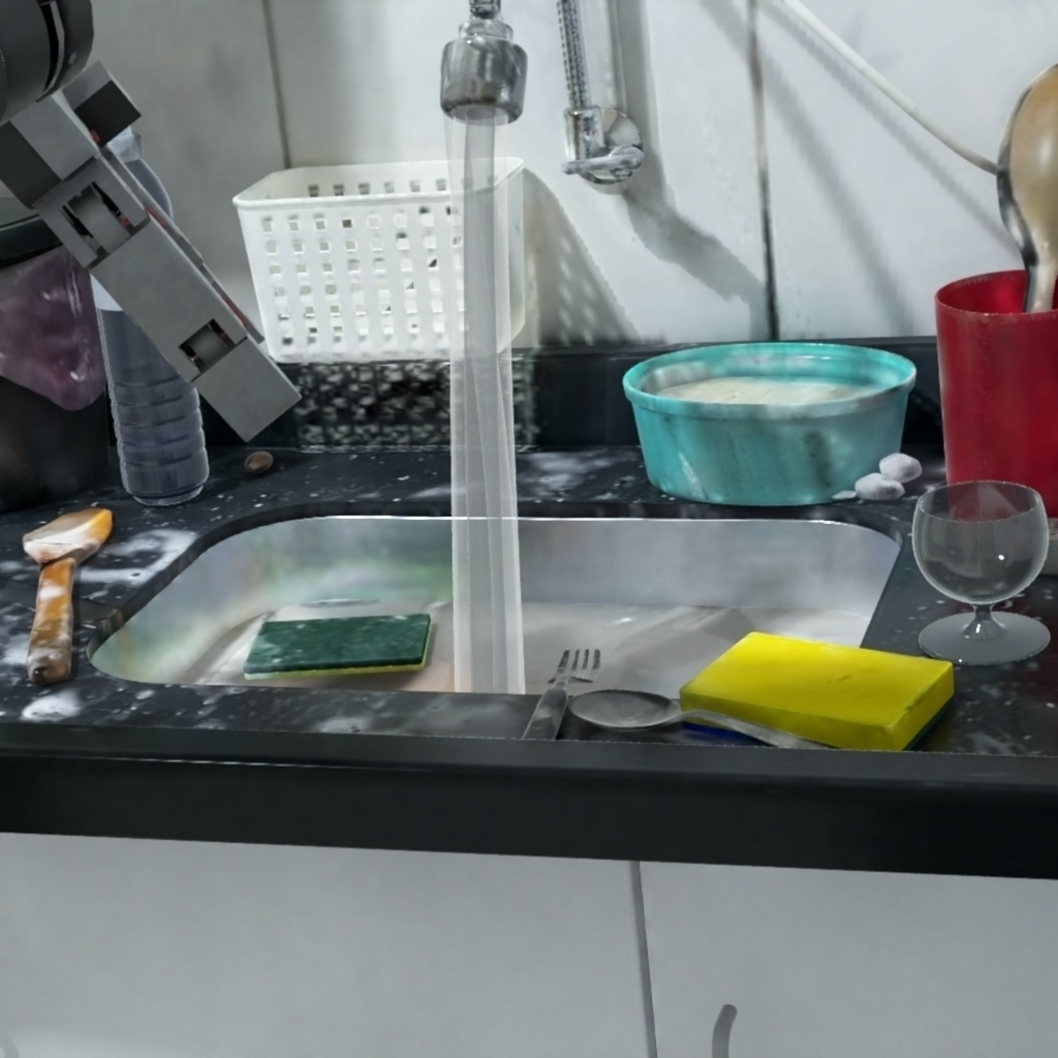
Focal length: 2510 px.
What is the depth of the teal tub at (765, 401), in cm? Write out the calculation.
Actual size: about 15.5 cm
Edge pixels: (636, 424), (904, 424)
Size in pixels = 904 - 636 = 268 px
Distance from the camera = focal length * actual size / size in pixels = 2510 * 15.5 / 268 = 145.2 cm
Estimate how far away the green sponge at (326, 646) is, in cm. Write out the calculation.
Actual size: about 10.5 cm
Edge pixels: (250, 650), (428, 641)
Size in pixels = sqrt((428 - 250)^2 + (650 - 641)^2) = 178 px
Distance from the camera = focal length * actual size / size in pixels = 2510 * 10.5 / 178 = 148.1 cm
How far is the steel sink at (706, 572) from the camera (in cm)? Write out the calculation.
Actual size: about 5.3 cm
Edge pixels: (705, 605), (708, 518)
Size in pixels = sqrt((708 - 705)^2 + (605 - 518)^2) = 87 px
Distance from the camera = focal length * actual size / size in pixels = 2510 * 5.3 / 87 = 152.9 cm
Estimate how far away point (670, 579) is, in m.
1.474
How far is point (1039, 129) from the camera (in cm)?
135.6
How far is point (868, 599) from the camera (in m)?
1.428
